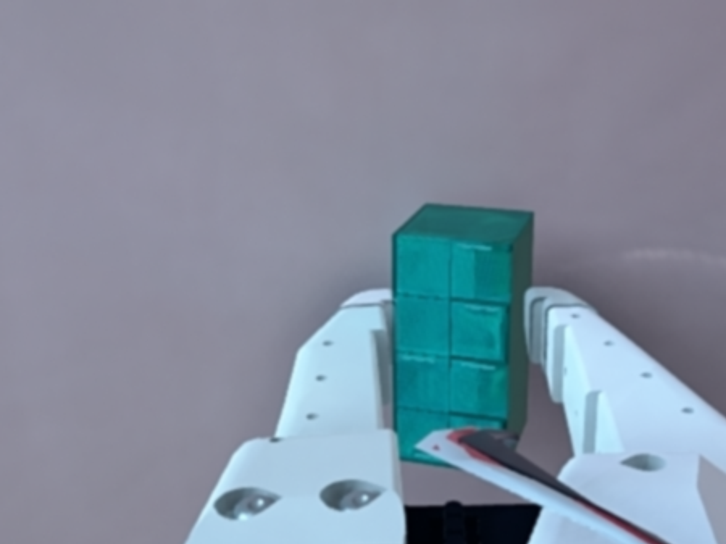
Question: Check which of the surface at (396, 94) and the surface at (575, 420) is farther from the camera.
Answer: surface at (396, 94)

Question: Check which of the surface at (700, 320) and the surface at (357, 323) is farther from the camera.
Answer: surface at (700, 320)

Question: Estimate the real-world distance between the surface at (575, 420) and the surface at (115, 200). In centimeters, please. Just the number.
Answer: 9

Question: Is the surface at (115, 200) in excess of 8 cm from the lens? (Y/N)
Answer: Y

